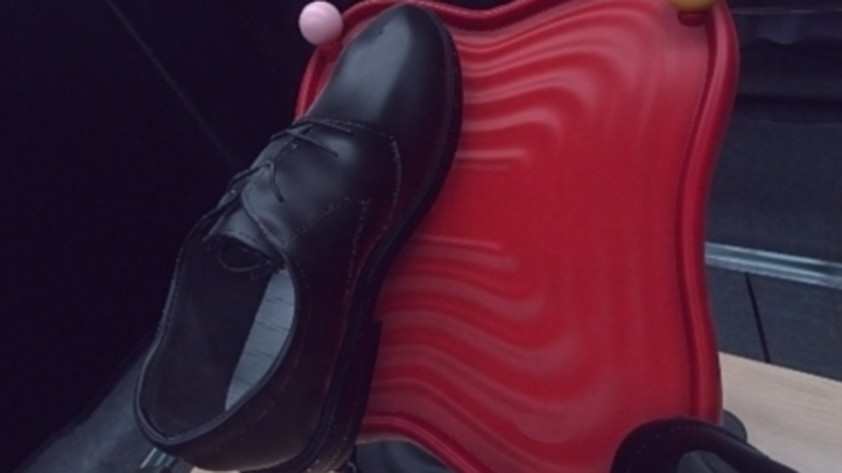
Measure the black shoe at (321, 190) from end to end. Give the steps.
Physical size ≈ 25.5 cm
Endpoints: (225, 472), (383, 10)
Size in pixels = sqrt((383 - 225)^2 + (472 - 10)^2) = 488 px
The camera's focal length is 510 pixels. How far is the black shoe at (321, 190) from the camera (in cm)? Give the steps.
Depth = focal length * physical size / size in pixels = 510 * 25.5 / 488 = 26.6 cm
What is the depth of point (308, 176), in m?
0.23
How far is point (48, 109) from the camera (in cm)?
133.8
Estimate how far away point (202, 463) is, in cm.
20.8
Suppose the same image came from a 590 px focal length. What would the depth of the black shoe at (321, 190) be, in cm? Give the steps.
Depth = focal length * physical size / size in pixels = 590 * 25.5 / 488 = 30.8 cm
